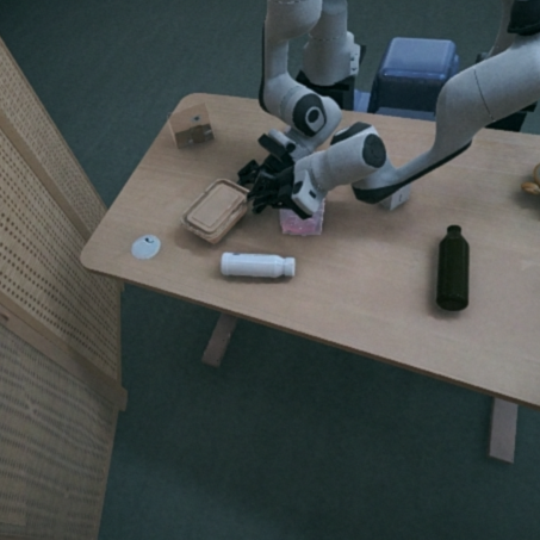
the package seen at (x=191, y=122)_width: 11.9 centimetres
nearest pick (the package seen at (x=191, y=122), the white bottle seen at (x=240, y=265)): The white bottle
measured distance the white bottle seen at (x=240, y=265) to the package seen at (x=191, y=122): 50.6 centimetres
